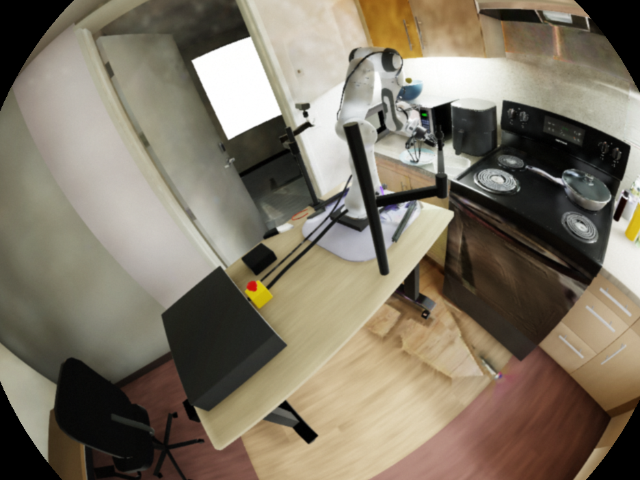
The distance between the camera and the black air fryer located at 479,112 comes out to 966 mm.
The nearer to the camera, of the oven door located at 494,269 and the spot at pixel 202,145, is the oven door located at 494,269.
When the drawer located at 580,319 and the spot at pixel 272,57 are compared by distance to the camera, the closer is the drawer located at 580,319.
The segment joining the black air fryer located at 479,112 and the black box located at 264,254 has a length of 1308 mm.
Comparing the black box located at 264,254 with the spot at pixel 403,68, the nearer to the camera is the black box located at 264,254.
